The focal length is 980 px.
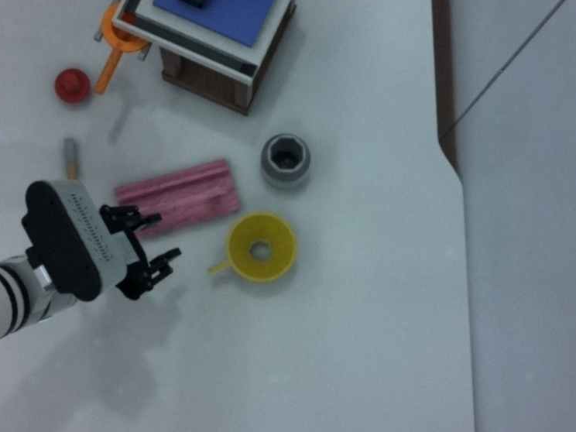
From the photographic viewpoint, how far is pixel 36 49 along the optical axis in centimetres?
107.4

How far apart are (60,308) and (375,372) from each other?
0.372m

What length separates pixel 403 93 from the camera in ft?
3.570

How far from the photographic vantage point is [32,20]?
3.542 ft

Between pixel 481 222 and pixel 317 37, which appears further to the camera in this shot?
pixel 317 37

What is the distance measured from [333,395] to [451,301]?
0.532 ft

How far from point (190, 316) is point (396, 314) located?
0.219 meters

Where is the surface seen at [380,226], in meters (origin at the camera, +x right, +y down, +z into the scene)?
(0.100, 0.011, 1.061)

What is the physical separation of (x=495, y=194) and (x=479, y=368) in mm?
191

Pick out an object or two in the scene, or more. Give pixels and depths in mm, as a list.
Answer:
- flask [293,151]: 1048 mm
- stopper [68,87]: 1029 mm
- funnel [285,235]: 1014 mm
- stand [227,70]: 936 mm

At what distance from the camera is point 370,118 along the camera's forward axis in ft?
3.547

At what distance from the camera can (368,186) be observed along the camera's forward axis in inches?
42.04

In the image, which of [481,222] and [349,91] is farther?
[349,91]

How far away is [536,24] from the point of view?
82.8cm

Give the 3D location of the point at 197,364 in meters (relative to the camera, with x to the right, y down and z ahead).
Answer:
(-0.095, 0.156, 1.025)

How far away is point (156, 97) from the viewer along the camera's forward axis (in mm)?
1072

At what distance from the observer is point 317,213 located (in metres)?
1.060

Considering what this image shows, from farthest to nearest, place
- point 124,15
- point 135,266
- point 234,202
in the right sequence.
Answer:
point 234,202
point 124,15
point 135,266
